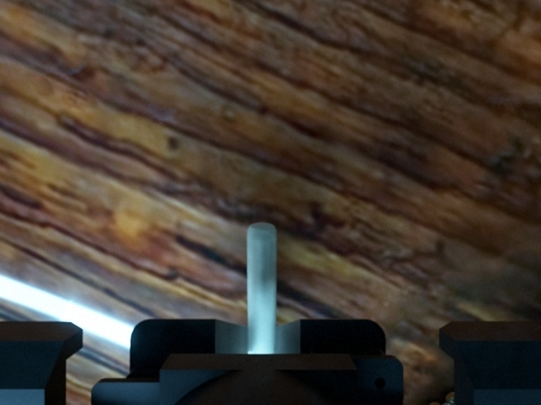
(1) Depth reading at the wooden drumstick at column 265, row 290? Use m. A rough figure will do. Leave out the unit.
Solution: 0.18
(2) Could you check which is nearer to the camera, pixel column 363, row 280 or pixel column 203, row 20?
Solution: pixel column 203, row 20
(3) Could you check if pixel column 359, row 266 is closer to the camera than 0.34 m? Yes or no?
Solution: yes
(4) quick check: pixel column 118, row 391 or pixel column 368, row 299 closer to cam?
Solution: pixel column 118, row 391
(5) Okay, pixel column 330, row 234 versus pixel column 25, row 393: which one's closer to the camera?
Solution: pixel column 25, row 393
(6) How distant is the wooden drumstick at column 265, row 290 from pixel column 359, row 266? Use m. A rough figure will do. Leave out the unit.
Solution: 0.06
